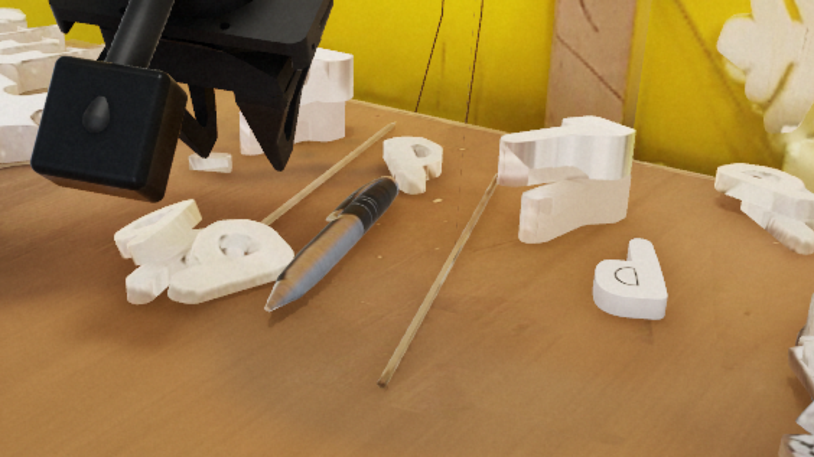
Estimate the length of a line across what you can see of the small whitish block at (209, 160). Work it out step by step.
Real size ≈ 2.1 cm
Opposite edges: (189, 159), (230, 163)
Size in the image = sqrt((230 - 189)^2 + (163 - 159)^2) = 41 px
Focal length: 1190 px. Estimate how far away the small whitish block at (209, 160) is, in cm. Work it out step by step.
Distance from the camera = focal length * real size / size in the image = 1190 * 2.1 / 41 = 61.0 cm
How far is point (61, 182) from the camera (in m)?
0.407
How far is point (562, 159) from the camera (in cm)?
55.4
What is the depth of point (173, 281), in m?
0.463
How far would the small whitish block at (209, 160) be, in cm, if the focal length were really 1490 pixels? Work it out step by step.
Distance from the camera = focal length * real size / size in the image = 1490 * 2.1 / 41 = 76.3 cm
